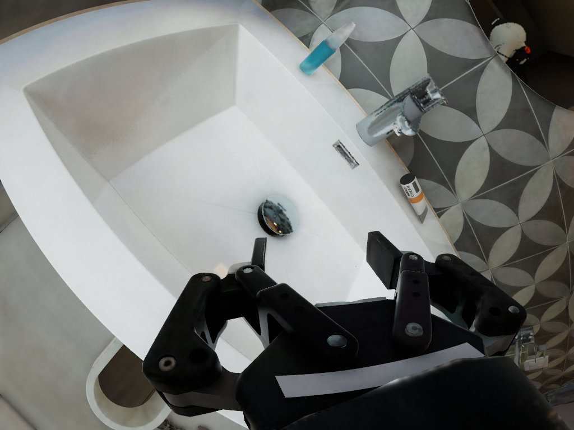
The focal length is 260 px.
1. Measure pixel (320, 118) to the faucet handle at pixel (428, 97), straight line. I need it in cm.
17.0
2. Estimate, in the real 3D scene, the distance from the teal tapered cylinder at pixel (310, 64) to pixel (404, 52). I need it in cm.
16.7
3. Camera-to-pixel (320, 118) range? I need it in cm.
38.2
